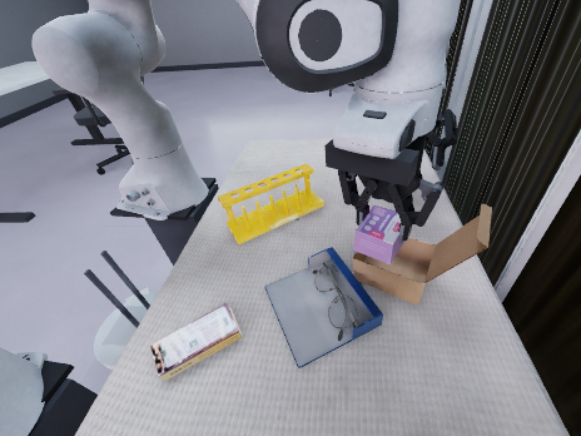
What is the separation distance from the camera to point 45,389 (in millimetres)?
408

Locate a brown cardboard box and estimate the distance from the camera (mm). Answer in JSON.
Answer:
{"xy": [475, 236], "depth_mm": 343}

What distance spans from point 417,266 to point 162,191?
0.568 metres

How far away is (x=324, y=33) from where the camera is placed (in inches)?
7.92

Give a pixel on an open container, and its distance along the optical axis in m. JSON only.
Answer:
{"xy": [309, 305], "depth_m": 0.452}

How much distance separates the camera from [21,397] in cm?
38.0

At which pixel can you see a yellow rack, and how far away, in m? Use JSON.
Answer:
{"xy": [241, 226], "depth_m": 0.611}

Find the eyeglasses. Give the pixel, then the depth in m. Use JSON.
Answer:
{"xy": [338, 307], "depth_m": 0.426}

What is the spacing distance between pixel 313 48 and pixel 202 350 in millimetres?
396

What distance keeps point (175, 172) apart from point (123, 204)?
0.631 ft

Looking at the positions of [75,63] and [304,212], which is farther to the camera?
[304,212]

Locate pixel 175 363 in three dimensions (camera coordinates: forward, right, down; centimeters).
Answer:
(39.2, -15.3, 20.1)

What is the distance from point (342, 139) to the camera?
256mm

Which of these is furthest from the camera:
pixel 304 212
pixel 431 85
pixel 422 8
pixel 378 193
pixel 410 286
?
pixel 304 212

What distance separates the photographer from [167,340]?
0.422 m

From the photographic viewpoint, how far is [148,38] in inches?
21.30

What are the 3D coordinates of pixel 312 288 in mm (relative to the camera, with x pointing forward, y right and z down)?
(476, 42, 124)

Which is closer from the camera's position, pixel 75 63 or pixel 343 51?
pixel 343 51

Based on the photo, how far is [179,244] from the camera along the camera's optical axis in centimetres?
77.3

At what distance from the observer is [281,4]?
19.6 cm

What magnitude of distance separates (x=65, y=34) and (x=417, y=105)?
1.640 ft
